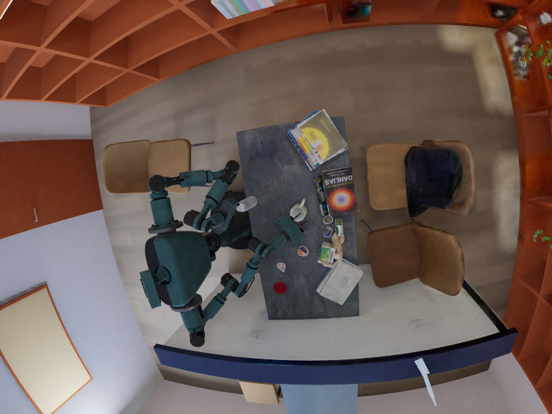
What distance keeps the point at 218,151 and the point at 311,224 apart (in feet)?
4.08

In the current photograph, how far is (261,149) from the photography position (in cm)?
137.5

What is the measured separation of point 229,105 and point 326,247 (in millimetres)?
1528

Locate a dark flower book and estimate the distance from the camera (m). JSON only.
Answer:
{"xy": [342, 187], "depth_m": 1.263}

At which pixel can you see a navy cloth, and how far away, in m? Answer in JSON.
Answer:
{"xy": [423, 169], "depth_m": 1.254}

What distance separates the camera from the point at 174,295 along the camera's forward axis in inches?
40.27

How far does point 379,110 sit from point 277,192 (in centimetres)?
115.9

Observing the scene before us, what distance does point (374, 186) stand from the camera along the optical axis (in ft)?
5.06

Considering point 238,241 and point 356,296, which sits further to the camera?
point 238,241

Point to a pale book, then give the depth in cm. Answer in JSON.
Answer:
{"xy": [339, 277], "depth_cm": 132.6}

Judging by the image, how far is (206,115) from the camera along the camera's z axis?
7.184 ft

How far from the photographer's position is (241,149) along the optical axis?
55.18 inches

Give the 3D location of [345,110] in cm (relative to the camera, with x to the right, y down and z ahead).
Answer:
(55.5, -77.4, 191.1)

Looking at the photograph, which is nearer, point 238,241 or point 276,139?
point 276,139

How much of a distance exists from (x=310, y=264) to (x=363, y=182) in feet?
3.01

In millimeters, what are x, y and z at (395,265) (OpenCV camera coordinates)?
(816, 399, 1595)

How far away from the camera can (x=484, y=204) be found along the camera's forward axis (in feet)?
5.72

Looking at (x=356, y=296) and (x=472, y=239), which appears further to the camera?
(x=472, y=239)

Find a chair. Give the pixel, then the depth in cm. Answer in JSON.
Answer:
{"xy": [407, 247], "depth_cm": 155.4}

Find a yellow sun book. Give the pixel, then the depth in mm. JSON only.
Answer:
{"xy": [321, 131], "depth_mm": 1176}

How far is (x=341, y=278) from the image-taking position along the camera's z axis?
1.32 metres

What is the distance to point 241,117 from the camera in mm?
2119
